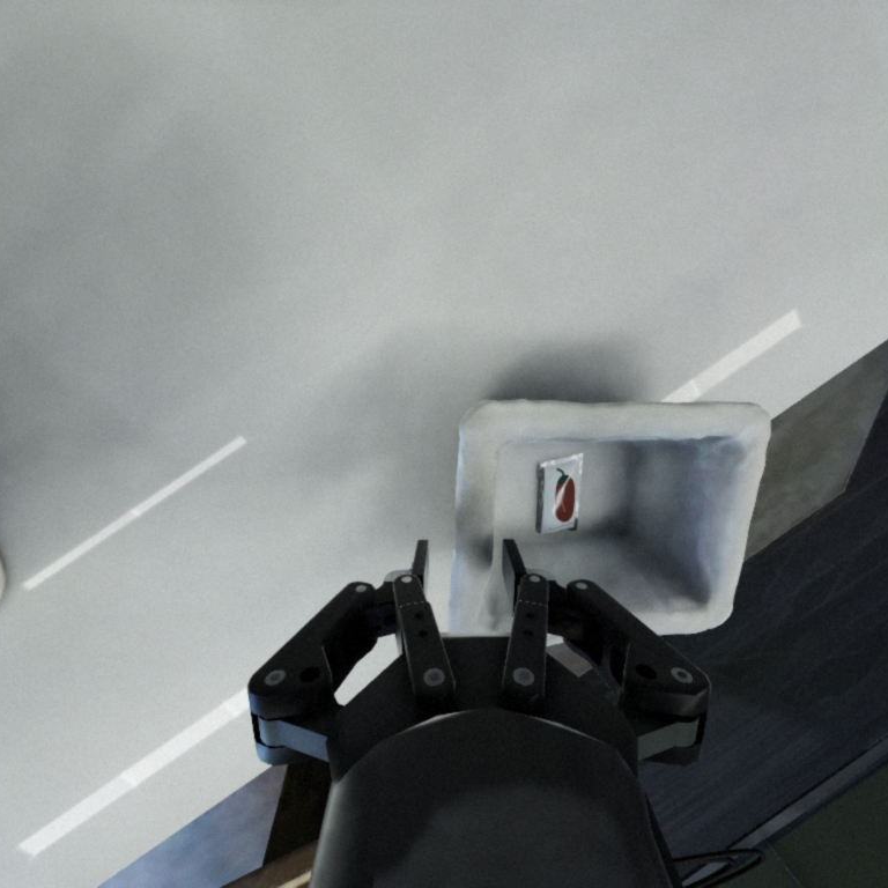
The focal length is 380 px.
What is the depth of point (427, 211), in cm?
24.4
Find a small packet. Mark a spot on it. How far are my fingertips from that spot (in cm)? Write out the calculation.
Where the fingertips would meet: at (466, 557), depth ≈ 21.2 cm
Small packet: at (565, 475), depth ≈ 28.6 cm
Ahead = object depth − fingertip depth = 28.6 − 21.2 = 7.4 cm
Right of the fingertips ≈ 7.9 cm
Down from the fingertips ≈ -3.8 cm
Total distance = √(ahead² + right² + down²) = √(7.4² + 7.9² + (-3.8)²) = 11.5 cm
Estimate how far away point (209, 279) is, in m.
0.233
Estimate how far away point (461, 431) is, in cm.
19.1
